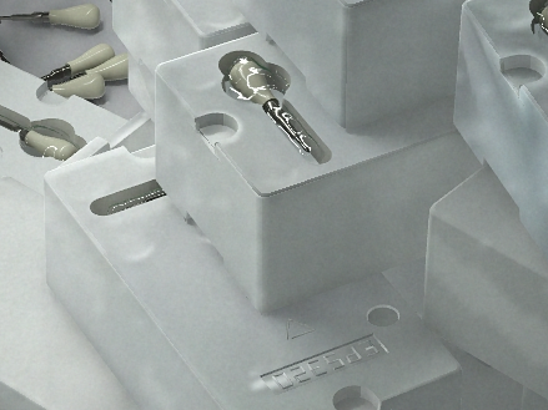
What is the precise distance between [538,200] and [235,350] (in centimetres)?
24.7

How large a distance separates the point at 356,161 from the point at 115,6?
338 millimetres

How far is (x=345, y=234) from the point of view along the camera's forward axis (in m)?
2.269

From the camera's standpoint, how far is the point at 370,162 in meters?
2.240

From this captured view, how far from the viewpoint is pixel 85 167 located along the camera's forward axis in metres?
2.397

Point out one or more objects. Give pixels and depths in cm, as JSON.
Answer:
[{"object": "cream handled screwdriver", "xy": [88, 18], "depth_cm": 304.9}]

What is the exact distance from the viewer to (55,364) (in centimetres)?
239.6

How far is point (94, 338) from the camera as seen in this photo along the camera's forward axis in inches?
94.35

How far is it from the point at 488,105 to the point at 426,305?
6.07 inches

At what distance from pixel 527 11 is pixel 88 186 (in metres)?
0.378

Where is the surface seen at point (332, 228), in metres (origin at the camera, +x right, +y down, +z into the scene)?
(0.041, 0.016, 2.259)

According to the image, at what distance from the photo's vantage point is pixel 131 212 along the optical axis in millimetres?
2360

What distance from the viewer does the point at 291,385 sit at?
2.224 metres

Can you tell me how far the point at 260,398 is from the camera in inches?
87.16

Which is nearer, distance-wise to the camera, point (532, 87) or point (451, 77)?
point (532, 87)

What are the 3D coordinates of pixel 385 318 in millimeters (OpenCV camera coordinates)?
(78, 79, 2278)

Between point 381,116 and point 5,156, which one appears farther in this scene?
point 5,156

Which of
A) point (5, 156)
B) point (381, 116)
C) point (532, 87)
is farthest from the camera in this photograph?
point (5, 156)
